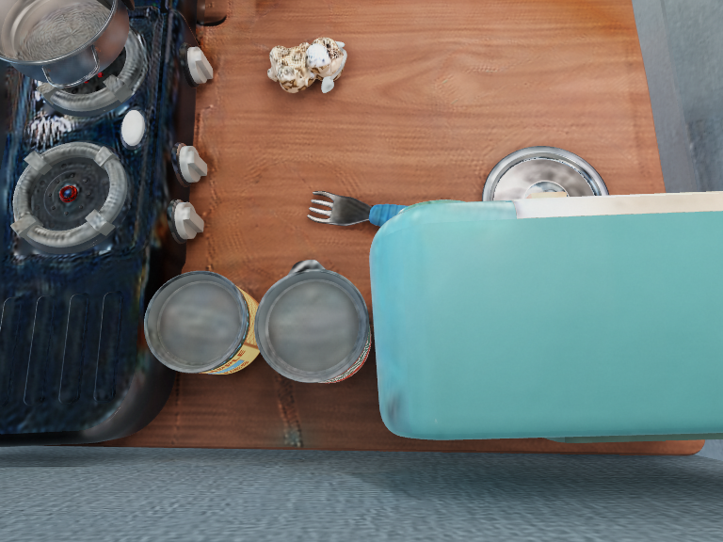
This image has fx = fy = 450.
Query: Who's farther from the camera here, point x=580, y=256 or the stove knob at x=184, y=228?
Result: the stove knob at x=184, y=228
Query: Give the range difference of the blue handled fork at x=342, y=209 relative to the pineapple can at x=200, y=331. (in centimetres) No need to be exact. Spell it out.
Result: seven centimetres
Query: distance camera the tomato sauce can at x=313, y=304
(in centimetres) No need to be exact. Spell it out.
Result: twenty-seven centimetres
